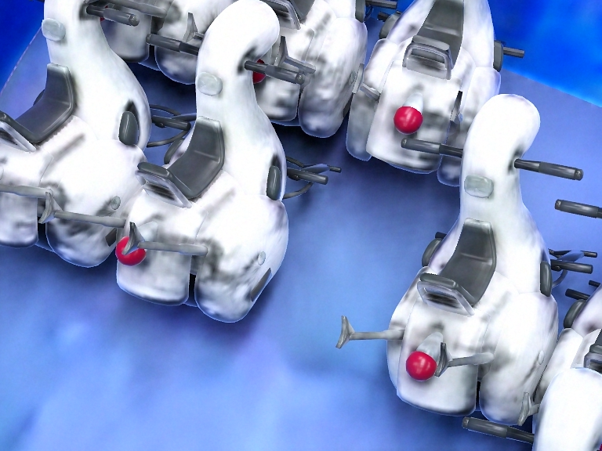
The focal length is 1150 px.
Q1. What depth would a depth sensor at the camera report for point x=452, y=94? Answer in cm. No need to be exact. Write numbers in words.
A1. Forty-eight centimetres

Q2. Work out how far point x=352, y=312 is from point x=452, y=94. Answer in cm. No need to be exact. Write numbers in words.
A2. Eleven centimetres

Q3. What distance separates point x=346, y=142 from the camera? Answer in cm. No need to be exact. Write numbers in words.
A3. Fifty-two centimetres

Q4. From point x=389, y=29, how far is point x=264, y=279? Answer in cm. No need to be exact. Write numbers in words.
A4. Thirteen centimetres

